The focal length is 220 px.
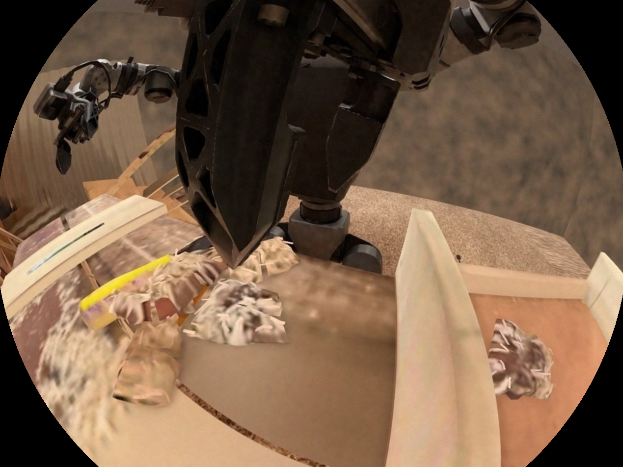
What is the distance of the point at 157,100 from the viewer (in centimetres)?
30.8

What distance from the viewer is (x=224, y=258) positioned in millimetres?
72

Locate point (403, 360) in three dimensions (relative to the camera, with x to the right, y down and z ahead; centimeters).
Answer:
(5.9, 8.2, 11.7)

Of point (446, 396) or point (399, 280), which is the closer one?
point (446, 396)

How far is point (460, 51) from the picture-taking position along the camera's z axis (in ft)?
0.477

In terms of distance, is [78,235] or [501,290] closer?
[501,290]

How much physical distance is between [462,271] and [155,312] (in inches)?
11.31

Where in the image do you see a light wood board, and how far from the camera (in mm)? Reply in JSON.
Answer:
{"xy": [133, 217], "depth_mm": 291}

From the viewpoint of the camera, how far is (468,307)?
8.0 cm

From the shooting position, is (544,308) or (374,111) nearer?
(374,111)

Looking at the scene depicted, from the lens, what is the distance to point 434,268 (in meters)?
0.107

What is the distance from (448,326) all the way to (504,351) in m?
0.119

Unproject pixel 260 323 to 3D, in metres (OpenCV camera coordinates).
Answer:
(-0.039, 0.070, 0.157)

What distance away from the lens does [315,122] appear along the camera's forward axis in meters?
0.296

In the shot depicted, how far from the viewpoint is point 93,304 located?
0.393 ft

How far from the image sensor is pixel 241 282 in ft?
0.649

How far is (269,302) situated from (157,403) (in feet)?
0.406

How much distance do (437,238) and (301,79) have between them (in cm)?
27.8
